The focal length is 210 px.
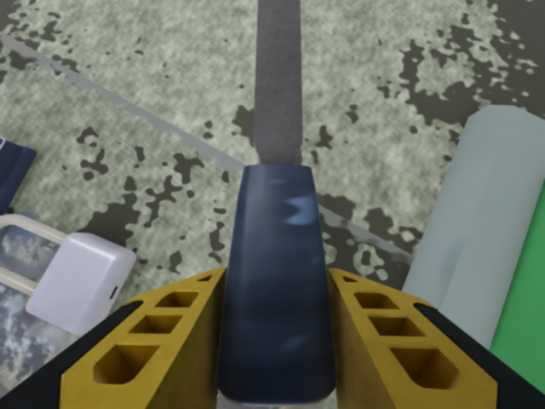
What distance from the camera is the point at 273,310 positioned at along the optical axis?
0.229 ft

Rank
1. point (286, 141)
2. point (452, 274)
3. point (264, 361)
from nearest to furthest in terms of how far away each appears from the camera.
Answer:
point (264, 361) → point (286, 141) → point (452, 274)

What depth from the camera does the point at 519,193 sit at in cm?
14.7

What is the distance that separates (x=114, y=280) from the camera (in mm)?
146

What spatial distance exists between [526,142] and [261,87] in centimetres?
20.1

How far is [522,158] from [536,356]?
12.9cm

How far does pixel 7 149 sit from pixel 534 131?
0.398 m

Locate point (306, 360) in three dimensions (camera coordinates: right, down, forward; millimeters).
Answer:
(11, 50, 67)

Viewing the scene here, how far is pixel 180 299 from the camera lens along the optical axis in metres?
0.074

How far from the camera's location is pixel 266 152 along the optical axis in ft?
0.287

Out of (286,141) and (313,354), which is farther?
(286,141)

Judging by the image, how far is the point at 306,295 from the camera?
71mm

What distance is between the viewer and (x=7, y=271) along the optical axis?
151mm

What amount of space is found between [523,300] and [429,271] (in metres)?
0.044

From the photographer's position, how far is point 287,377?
0.066 metres

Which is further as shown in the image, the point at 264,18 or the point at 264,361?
the point at 264,18

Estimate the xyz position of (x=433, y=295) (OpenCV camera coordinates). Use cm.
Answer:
(10.6, 6.0, 13.9)

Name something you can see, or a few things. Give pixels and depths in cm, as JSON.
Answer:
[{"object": "metal file", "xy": [274, 271], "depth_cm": 7.2}, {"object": "padlock", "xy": [80, 280], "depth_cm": 14.1}]
